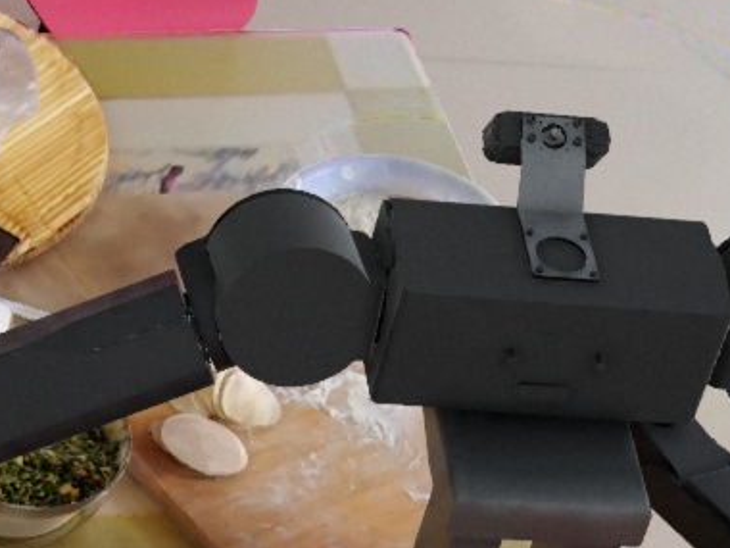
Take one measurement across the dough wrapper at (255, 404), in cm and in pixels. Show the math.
Real span ≈ 6.0 cm
Opposite edges: (225, 388), (278, 417)
Span in the image = √((278 - 225)² + (417 - 388)²) = 60 px
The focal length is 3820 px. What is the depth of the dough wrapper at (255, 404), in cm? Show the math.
Depth = focal length · real span / span in the image = 3820 · 6.0 / 60 = 382.0 cm
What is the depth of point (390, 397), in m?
2.92
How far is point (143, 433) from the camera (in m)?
3.58
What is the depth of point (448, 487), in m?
2.88
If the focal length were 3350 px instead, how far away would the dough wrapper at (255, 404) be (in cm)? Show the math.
Depth = focal length · real span / span in the image = 3350 · 6.0 / 60 = 335.0 cm
